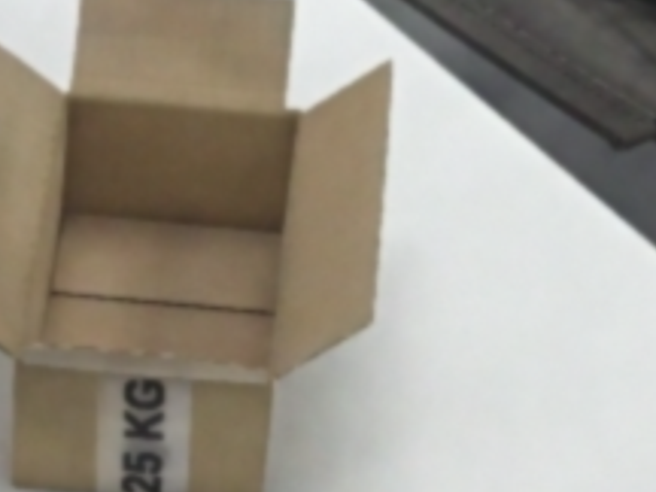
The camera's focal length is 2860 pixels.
**How far from the camera would you say the point at (x=171, y=156) is in centimeters? A rough figure will do. Just the number.**
171

**Please verify whether the lens is less than 400 cm from the brown cardboard box at (x=144, y=174). Yes or no?**
yes

**Which is the more faraway one, the point at (x=347, y=47) or the point at (x=520, y=113)?**
point at (x=520, y=113)

**Depth reading at the point at (x=150, y=359) in centimeters? A rough figure will do. Just the number.**
147

**Measure how far the brown cardboard box at (x=144, y=174) and the point at (x=520, y=113) are from each other. (in centimeters) A rough figure will do. Just the number.**
136

**Is the camera more than 100 cm away from the point at (x=487, y=411)? Yes or no?**
yes

